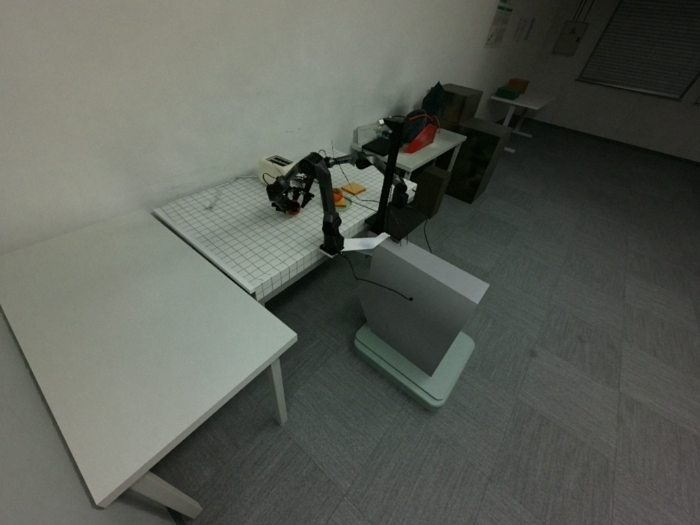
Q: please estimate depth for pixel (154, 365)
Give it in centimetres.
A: approximately 86 cm
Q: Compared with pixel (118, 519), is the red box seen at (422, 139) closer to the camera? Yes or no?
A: no
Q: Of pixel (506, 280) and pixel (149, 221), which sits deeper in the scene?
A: pixel (506, 280)
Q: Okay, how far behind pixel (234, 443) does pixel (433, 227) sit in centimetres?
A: approximately 158 cm
